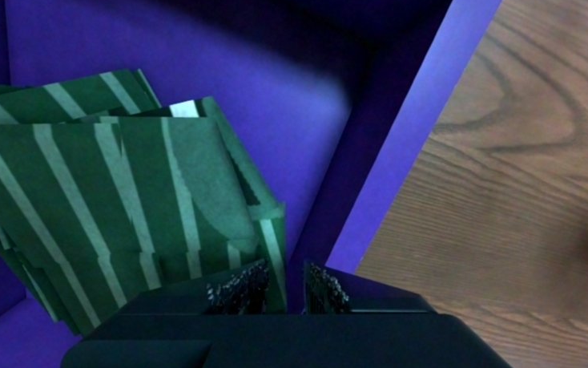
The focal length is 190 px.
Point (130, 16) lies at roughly 5 in from the camera.
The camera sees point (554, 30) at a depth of 6 in.
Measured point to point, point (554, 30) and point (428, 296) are 11 in apart.
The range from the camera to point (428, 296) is 10 in.
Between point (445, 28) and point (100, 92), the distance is 8 in.
